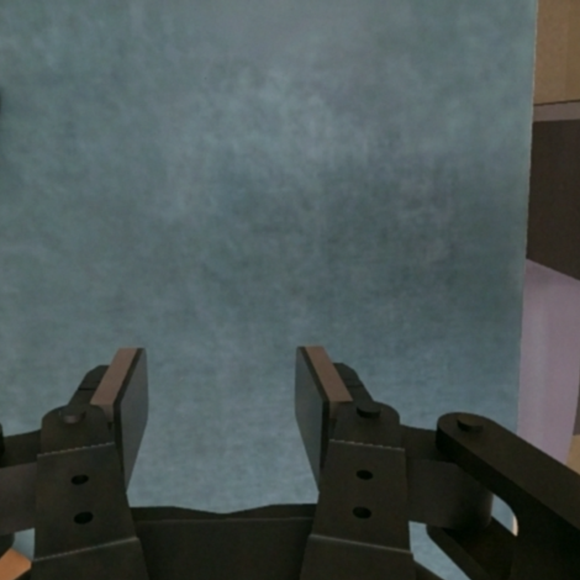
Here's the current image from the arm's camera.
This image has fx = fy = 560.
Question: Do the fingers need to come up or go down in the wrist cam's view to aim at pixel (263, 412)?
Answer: It has to go down to point at pixel (263, 412).

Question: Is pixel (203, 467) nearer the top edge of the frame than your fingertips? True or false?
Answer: False.

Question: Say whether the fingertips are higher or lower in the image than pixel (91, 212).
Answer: In the image, the fingertips appear lower than pixel (91, 212).

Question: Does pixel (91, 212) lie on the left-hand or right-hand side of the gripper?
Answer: Left, as far as I can tell.

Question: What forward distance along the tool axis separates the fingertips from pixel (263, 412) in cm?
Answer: About 26.9 cm.

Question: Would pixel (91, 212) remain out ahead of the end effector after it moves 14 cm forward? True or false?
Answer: true

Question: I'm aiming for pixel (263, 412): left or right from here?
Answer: Right, I think.

